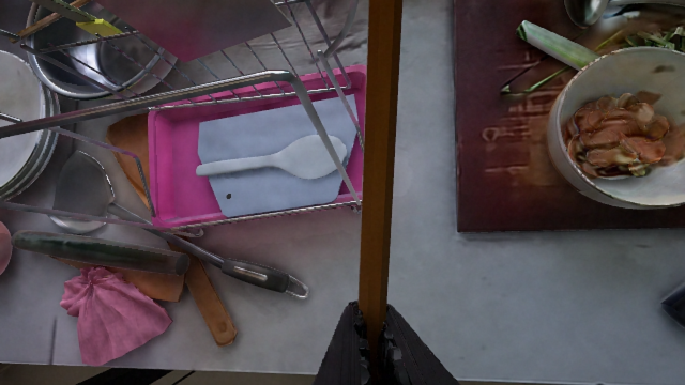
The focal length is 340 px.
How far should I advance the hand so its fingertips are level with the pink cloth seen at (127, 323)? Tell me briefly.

Approximately 9.3 inches.

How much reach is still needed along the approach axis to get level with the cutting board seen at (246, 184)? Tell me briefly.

11.0 inches ahead.

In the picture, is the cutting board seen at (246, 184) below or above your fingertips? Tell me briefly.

In the picture, the cutting board seen at (246, 184) is above the fingertips.

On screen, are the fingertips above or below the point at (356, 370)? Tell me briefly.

In the image, the fingertips are above the point at (356, 370).

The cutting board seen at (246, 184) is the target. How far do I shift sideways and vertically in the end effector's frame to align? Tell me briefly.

Go 4.4 inches left and 3.1 inches down.

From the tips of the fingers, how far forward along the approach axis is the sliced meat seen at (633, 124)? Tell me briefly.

Roughly 9.8 inches.

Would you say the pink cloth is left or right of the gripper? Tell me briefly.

Going by the photo, left.

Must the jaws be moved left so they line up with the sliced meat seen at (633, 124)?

No

